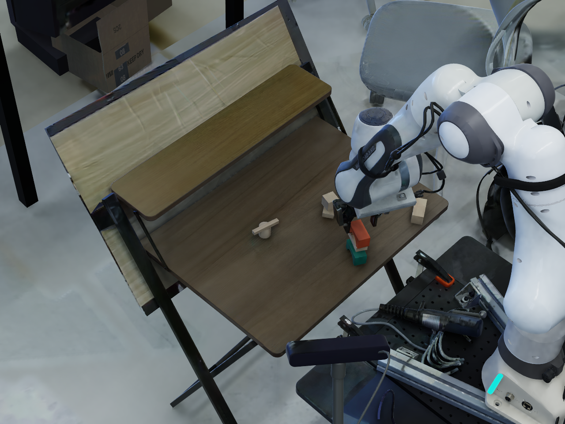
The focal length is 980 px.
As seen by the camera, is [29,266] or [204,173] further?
[29,266]

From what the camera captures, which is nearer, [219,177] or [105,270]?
[219,177]

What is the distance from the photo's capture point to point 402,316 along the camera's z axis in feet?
7.062

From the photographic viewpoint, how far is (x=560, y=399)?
1.879 m

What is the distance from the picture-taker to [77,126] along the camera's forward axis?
87.78 inches

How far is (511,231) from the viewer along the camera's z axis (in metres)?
3.252

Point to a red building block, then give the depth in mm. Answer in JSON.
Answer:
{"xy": [358, 232], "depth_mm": 2270}

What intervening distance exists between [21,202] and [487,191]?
5.277 feet

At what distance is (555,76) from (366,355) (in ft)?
8.258

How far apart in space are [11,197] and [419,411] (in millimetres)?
1855

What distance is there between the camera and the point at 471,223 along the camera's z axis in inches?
131.64

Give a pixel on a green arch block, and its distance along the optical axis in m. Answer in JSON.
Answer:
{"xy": [360, 259], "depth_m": 2.288}

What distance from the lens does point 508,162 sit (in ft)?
5.282

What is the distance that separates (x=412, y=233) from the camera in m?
2.371

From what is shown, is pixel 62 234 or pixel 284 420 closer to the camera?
pixel 284 420

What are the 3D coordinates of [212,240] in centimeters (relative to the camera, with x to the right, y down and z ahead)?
(-16.8, 6.8, 233.7)

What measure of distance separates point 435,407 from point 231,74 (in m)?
0.984

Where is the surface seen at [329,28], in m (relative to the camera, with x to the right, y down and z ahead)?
(0.194, -0.755, 4.040)

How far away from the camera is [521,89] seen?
1.610 metres
